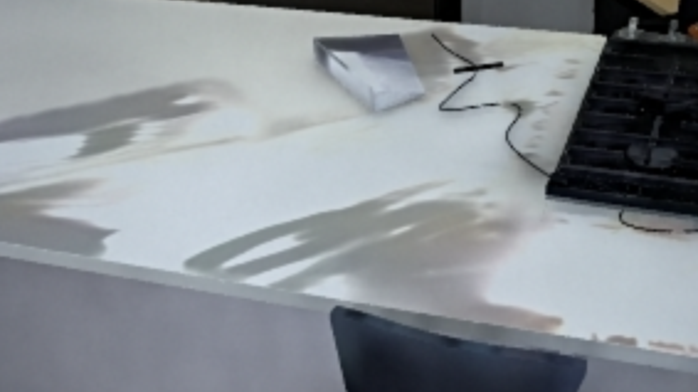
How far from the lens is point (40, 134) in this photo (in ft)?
7.40

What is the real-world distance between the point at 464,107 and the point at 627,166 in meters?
0.33

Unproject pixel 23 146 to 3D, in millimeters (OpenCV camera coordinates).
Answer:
(-619, -94, 2221)

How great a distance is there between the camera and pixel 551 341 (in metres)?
1.72

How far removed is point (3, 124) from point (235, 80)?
1.537ft

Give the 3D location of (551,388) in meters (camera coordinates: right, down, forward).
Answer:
(0.259, 0.248, 1.539)

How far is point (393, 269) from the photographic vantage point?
6.064ft

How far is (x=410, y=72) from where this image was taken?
2.36 metres

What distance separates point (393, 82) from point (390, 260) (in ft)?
1.74

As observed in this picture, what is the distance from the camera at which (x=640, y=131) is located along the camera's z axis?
2.18 meters

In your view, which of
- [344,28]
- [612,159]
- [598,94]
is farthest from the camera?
[344,28]

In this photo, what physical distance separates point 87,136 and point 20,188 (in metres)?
0.19

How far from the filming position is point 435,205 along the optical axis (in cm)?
198.7

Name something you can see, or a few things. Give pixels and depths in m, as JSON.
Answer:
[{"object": "black stovetop", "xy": [580, 151], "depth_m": 2.050}]

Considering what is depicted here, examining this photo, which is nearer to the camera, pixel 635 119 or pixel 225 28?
pixel 635 119

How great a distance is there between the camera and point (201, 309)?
2.16 meters

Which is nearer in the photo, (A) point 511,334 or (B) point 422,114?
(A) point 511,334

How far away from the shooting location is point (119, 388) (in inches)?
93.07
